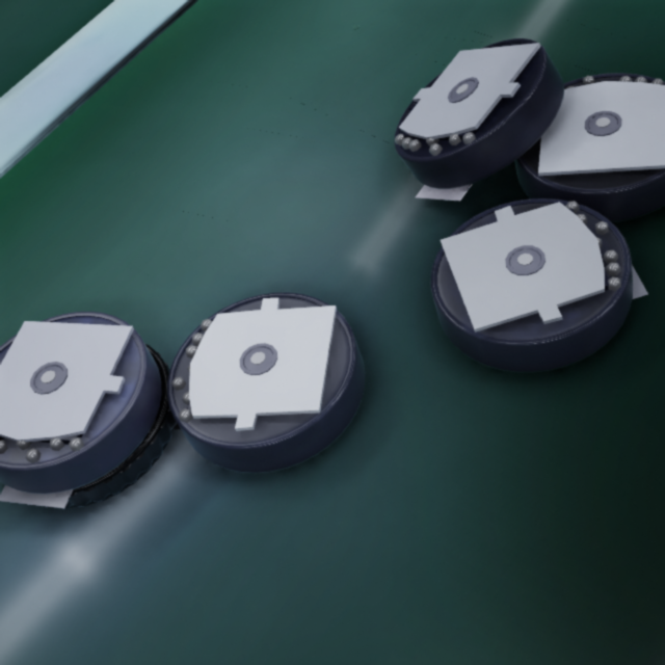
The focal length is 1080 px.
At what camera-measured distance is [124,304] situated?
0.341 meters

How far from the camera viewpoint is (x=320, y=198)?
13.81 inches

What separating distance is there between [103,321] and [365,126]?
4.76 inches

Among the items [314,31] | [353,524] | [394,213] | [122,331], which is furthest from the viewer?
[314,31]

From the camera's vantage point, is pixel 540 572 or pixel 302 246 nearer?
pixel 540 572

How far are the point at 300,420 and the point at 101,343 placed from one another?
0.060m

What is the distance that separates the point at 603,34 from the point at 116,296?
18.7 centimetres

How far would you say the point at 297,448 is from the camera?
0.278 m

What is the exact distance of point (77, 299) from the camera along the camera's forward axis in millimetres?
348

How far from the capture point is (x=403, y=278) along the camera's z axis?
0.319 m

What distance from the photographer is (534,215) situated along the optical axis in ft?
0.982

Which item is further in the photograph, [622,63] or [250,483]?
[622,63]

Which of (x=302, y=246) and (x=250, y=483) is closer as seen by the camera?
(x=250, y=483)

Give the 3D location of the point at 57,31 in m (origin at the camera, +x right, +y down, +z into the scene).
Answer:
(-0.120, -0.131, 0.470)

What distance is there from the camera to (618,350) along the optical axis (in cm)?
28.3

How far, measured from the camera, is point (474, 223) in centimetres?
30.7

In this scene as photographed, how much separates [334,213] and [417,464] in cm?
10.2

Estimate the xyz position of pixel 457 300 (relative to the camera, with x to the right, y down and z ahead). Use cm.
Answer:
(3.4, -0.9, 29.0)

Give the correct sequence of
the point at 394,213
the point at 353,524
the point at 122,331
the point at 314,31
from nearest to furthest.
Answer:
1. the point at 353,524
2. the point at 122,331
3. the point at 394,213
4. the point at 314,31

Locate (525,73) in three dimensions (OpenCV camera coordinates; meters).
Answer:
(0.057, -0.077, 0.318)

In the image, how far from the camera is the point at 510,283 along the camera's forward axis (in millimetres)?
286

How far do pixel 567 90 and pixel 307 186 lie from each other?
0.089m

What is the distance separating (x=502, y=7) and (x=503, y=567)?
0.739 feet
